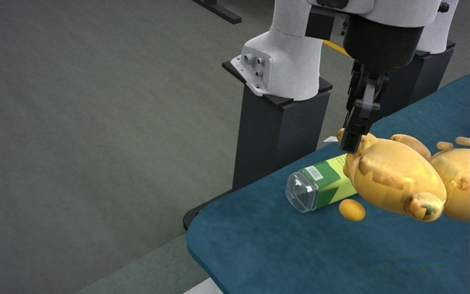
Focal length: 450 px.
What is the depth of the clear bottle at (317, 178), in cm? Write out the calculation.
Actual span ≈ 6.8 cm
Edges: (313, 164), (326, 204)
Span in pixels = √((326 − 313)² + (204 − 164)²) = 42 px
Depth = focal length × actual span ÷ span in pixels = 450 × 6.8 ÷ 42 = 72.9 cm
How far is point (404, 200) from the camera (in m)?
0.515
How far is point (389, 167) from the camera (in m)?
0.514
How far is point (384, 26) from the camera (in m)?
0.439
